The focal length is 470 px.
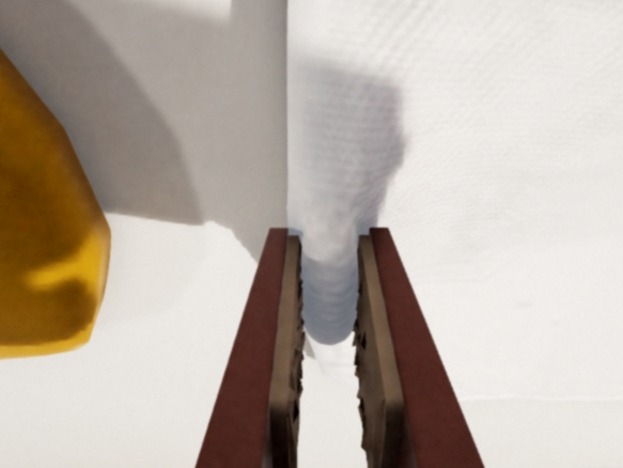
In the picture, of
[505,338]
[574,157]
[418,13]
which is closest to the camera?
[418,13]

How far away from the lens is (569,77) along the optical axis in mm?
80

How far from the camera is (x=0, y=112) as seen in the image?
0.271 ft

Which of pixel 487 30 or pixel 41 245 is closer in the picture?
pixel 487 30

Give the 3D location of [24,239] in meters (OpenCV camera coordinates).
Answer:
(-0.058, 0.001, 0.095)

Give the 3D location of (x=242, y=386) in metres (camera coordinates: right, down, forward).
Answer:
(-0.008, 0.017, 0.053)

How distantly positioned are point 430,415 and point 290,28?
5.4 centimetres

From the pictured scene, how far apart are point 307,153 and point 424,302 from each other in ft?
0.26

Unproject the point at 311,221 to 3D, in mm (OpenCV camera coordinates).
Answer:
(0, -2, 76)

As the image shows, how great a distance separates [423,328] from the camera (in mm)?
61

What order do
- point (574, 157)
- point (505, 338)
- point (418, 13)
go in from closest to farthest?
point (418, 13) < point (574, 157) < point (505, 338)

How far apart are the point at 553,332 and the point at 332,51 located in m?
0.14

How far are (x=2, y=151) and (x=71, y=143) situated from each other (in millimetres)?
19

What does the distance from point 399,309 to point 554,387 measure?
175 millimetres

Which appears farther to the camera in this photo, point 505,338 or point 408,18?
point 505,338

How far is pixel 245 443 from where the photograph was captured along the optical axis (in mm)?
47

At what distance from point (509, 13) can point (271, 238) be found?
51 mm

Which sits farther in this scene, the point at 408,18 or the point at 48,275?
the point at 48,275

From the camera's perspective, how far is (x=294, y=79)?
71mm

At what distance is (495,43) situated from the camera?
0.07 metres

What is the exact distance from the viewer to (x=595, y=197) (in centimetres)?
10.6

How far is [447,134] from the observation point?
0.08 meters

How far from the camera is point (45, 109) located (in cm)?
9.4
